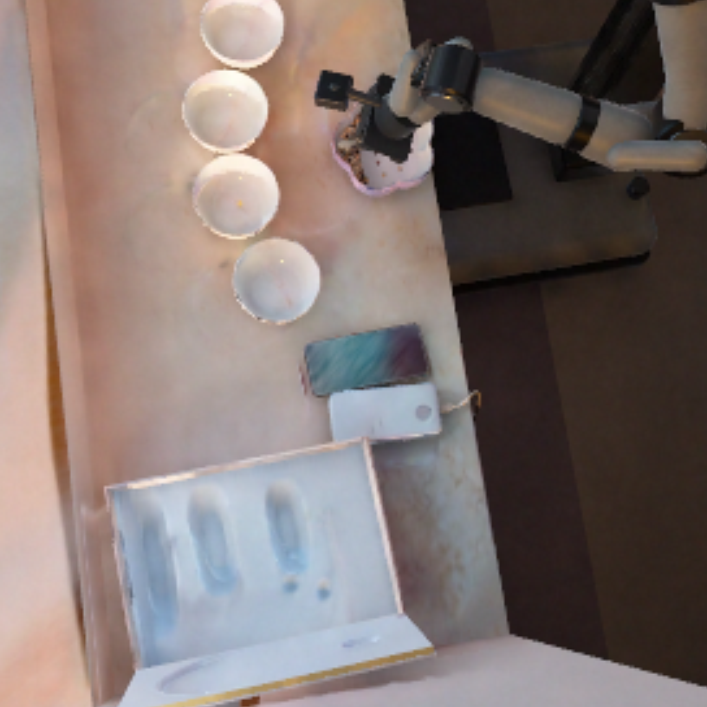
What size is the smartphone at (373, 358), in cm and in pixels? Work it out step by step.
Actual span ≈ 16.8 cm
Edge pixels: (306, 371), (426, 348)
Span in pixels = sqrt((426 - 306)^2 + (371 - 348)^2) = 122 px
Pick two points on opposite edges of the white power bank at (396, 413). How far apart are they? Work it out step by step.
Actual span ≈ 14.6 cm
Edge pixels: (330, 420), (438, 409)
Span in pixels = sqrt((438 - 330)^2 + (420 - 409)^2) = 109 px
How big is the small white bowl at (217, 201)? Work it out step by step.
Actual span ≈ 11.7 cm
Edge pixels: (205, 165), (266, 225)
Span in pixels = sqrt((266 - 205)^2 + (225 - 165)^2) = 86 px
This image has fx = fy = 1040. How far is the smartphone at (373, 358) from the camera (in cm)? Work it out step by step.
Distance from the camera = focal length * actual span / span in pixels = 1040 * 16.8 / 122 = 143.2 cm
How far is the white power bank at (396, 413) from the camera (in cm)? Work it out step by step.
Distance from the camera = focal length * actual span / span in pixels = 1040 * 14.6 / 109 = 139.3 cm
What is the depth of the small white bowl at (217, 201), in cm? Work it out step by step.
Distance from the camera = focal length * actual span / span in pixels = 1040 * 11.7 / 86 = 141.5 cm
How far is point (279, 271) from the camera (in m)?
1.455
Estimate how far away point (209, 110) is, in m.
1.494
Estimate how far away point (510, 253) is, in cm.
205.8
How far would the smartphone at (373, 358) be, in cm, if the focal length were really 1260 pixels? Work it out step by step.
Distance from the camera = focal length * actual span / span in pixels = 1260 * 16.8 / 122 = 173.5 cm
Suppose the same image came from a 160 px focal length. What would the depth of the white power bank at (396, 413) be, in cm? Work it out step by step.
Distance from the camera = focal length * actual span / span in pixels = 160 * 14.6 / 109 = 21.4 cm
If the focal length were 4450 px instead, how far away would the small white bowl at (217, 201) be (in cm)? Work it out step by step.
Distance from the camera = focal length * actual span / span in pixels = 4450 * 11.7 / 86 = 605.4 cm
